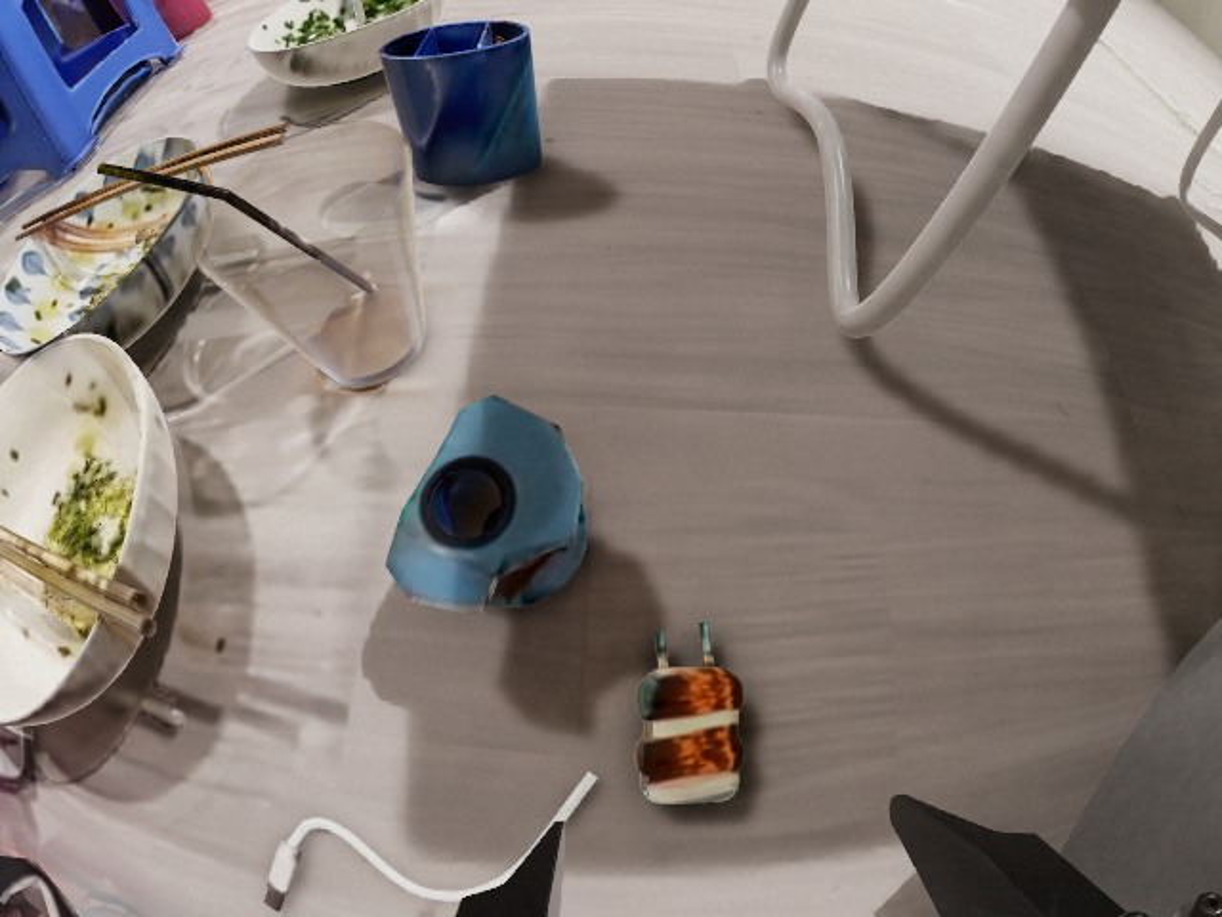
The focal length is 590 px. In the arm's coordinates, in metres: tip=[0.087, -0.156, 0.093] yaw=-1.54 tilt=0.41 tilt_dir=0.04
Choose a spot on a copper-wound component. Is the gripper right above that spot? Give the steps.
Copper-wound component: at (707, 702)
Going straight down, the gripper lands at: (682, 773)
Error right in the picture ~ 0.009 m
Error up in the picture ~ 0.026 m
Picture right, in the arm's axes = (cos(yaw), sin(yaw)) = (cos(-1.54), sin(-1.54)) = (0.031, -1.000)
Picture up, in the arm's axes = (-sin(yaw), cos(yaw)) = (1.000, 0.031)
Move = error right * picture right + error up * picture up = 0.009 * (0.031, -1.000) + 0.026 * (1.000, 0.031) = (0.026, -0.008) m
New position = tip + move = (0.087, -0.156) + (0.026, -0.008) = (0.113, -0.164) m
Distance to move = sqrt(0.026**2 + (-0.008)**2) = 0.027 m
Lined up (within 0.02 m)? 0.027 >= 0.02, so no
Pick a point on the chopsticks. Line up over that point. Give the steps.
Chopsticks: at (134, 602)
Going straight down, the gripper lands at: (682, 773)
Error right in the picture ~ -0.191 m
Error up in the picture ~ 0.041 m
Picture right, in the arm's axes = (cos(yaw), sin(yaw)) = (cos(-1.54), sin(-1.54)) = (0.031, -1.000)
Picture up, in the arm's axes = (-sin(yaw), cos(yaw)) = (1.000, 0.031)
Move = error right * picture right + error up * picture up = -0.191 * (0.031, -1.000) + 0.041 * (1.000, 0.031) = (0.035, 0.192) m
New position = tip + move = (0.087, -0.156) + (0.035, 0.192) = (0.122, 0.036) m
Distance to move = sqrt(0.035**2 + 0.192**2) = 0.195 m
Lined up before moving (within 0.02 m)? 0.195 >= 0.02, so no
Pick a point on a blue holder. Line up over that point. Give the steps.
Blue holder: at (468, 102)
Going straight down, the gripper lands at: (682, 773)
Error right in the picture ~ -0.105 m
Error up in the picture ~ 0.319 m
Picture right, in the arm's axes = (cos(yaw), sin(yaw)) = (cos(-1.54), sin(-1.54)) = (0.031, -1.000)
Picture up, in the arm's axes = (-sin(yaw), cos(yaw)) = (1.000, 0.031)
Move = error right * picture right + error up * picture up = -0.105 * (0.031, -1.000) + 0.319 * (1.000, 0.031) = (0.316, 0.115) m
New position = tip + move = (0.087, -0.156) + (0.316, 0.115) = (0.403, -0.041) m
Distance to move = sqrt(0.316**2 + 0.115**2) = 0.336 m
Lined up before moving (within 0.02 m)? 0.336 >= 0.02, so no
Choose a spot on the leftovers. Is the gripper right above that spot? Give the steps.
Leftovers: at (63, 530)
Going straight down, the gripper lands at: (682, 773)
Error right in the picture ~ -0.330 m
Error up in the picture ~ 0.079 m
Picture right, in the arm's axes = (cos(yaw), sin(yaw)) = (cos(-1.54), sin(-1.54)) = (0.031, -1.000)
Picture up, in the arm's axes = (-sin(yaw), cos(yaw)) = (1.000, 0.031)
Move = error right * picture right + error up * picture up = -0.330 * (0.031, -1.000) + 0.079 * (1.000, 0.031) = (0.069, 0.332) m
New position = tip + move = (0.087, -0.156) + (0.069, 0.332) = (0.156, 0.176) m
Distance to move = sqrt(0.069**2 + 0.332**2) = 0.339 m
Lined up (within 0.02 m)? 0.339 >= 0.02, so no
